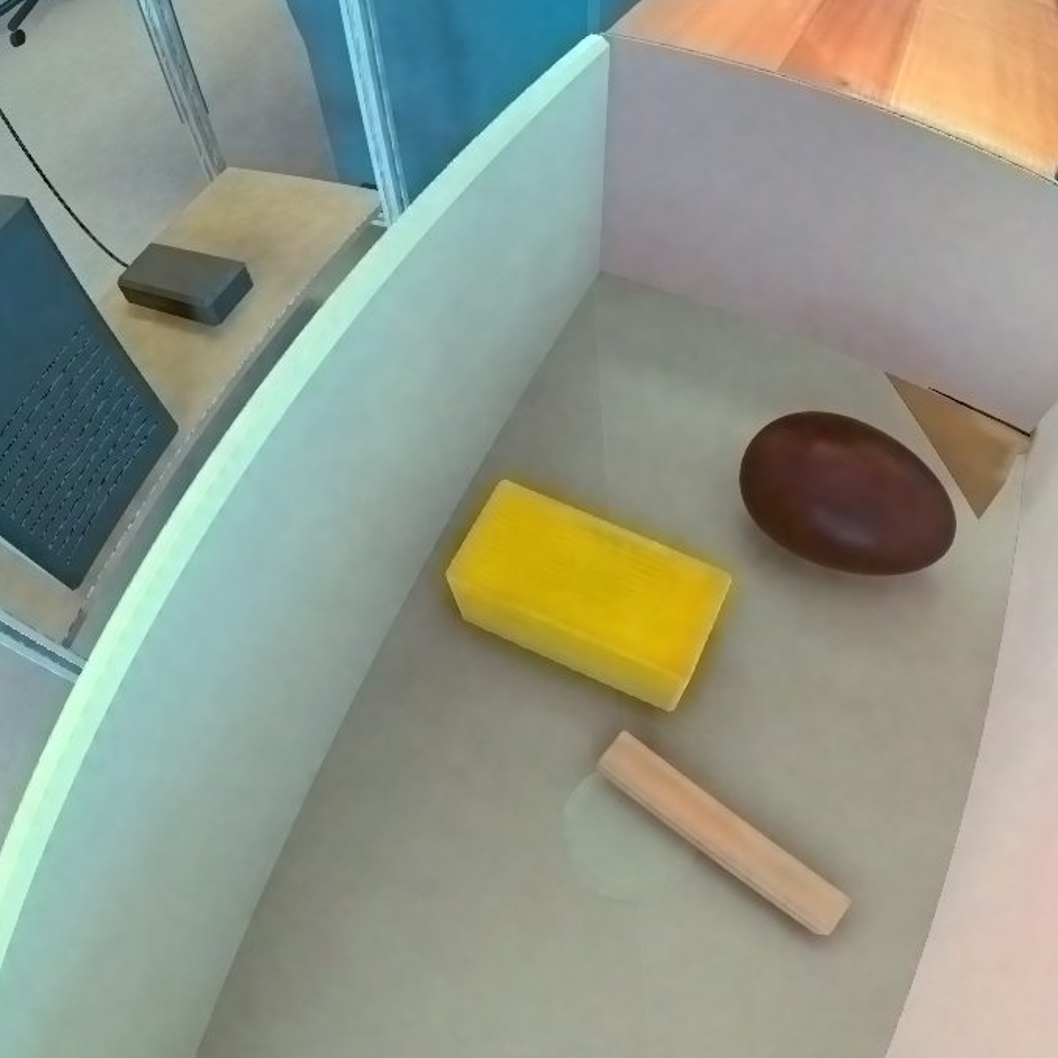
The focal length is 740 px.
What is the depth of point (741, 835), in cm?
16.5
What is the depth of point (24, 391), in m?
0.353
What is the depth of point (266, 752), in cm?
14.4
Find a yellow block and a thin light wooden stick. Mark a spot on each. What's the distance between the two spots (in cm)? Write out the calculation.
Yellow block: pixel (557, 597), depth ≈ 16.5 cm
Thin light wooden stick: pixel (639, 771), depth ≈ 17.0 cm
Offset across the image ≈ 4.4 cm
Depth offset = 17.0 - 16.5 = 0.5 cm
Distance = √(offset across the image² + depth offset²) = √(4.4² + 0.5²) = 4.4 cm
